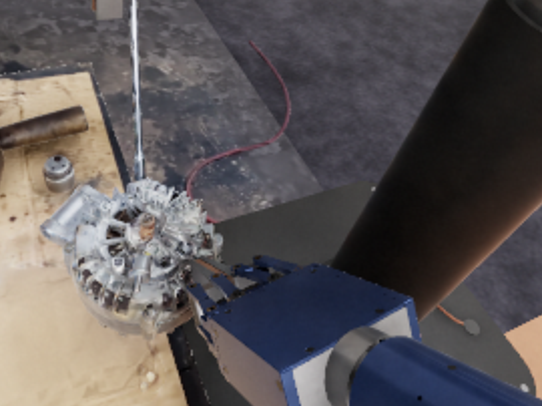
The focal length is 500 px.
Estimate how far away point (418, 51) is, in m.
2.149
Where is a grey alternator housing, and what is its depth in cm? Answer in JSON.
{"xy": [139, 248], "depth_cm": 42.1}
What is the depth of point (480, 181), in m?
0.501
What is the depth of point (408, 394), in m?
0.185
